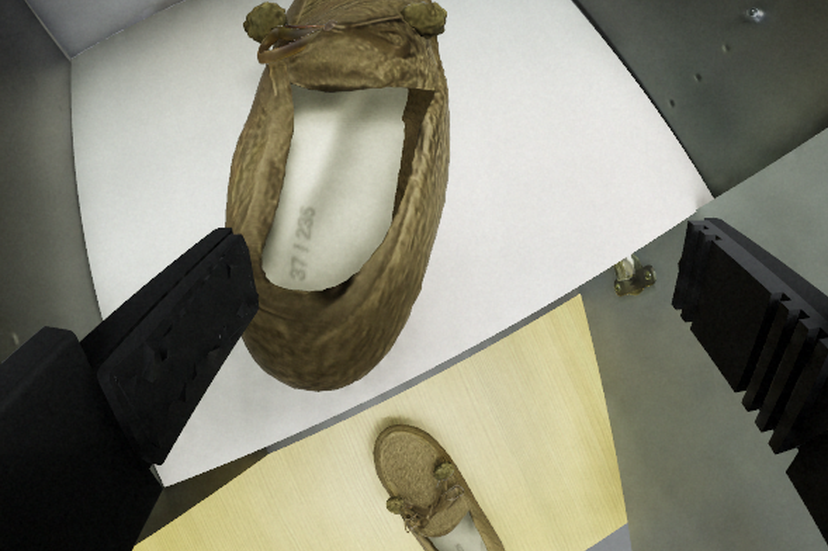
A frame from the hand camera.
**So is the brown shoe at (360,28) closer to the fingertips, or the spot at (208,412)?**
The brown shoe at (360,28)

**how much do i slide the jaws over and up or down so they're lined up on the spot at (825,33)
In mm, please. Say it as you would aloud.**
Right: one hundred seventy-seven millimetres; up: sixty-four millimetres

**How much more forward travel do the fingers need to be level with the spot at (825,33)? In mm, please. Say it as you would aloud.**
One hundred eleven millimetres

